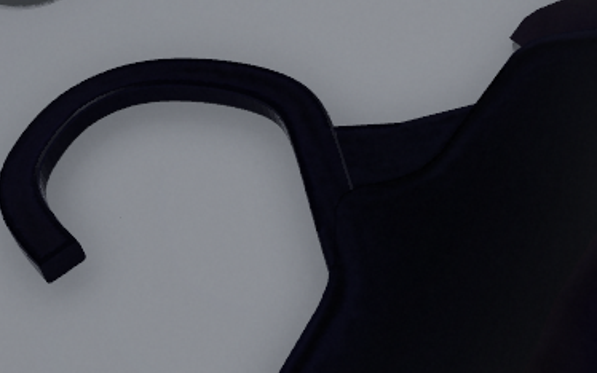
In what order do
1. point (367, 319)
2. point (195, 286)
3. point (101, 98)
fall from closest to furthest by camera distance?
point (367, 319) → point (195, 286) → point (101, 98)

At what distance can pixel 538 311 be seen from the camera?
0.640 ft

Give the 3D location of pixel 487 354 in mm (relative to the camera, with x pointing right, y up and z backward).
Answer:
(29, -26, -192)

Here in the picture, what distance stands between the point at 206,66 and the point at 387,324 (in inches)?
3.15

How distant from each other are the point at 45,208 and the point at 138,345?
1.39 inches

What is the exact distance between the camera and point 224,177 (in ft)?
0.80

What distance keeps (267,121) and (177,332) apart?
5.3cm

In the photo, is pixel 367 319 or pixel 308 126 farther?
pixel 308 126

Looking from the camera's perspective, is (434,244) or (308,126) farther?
(308,126)

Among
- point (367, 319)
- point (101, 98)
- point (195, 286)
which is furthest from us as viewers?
point (101, 98)

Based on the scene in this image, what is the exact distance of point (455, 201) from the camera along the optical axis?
0.21m

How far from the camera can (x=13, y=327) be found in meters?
0.23

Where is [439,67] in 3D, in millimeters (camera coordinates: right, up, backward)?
(28, 24, -253)

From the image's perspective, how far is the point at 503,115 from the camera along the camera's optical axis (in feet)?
0.74

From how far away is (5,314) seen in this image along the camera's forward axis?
232mm

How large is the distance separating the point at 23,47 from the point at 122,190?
0.197ft

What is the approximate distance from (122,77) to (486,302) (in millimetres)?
99

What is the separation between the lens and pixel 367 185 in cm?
22.2

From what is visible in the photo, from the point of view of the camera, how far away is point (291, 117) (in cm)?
24.0

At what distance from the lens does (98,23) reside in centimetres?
29.0

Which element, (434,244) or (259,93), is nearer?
(434,244)

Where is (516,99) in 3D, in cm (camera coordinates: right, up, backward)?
(4.0, 1.6, -22.9)

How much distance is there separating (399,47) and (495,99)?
36 mm
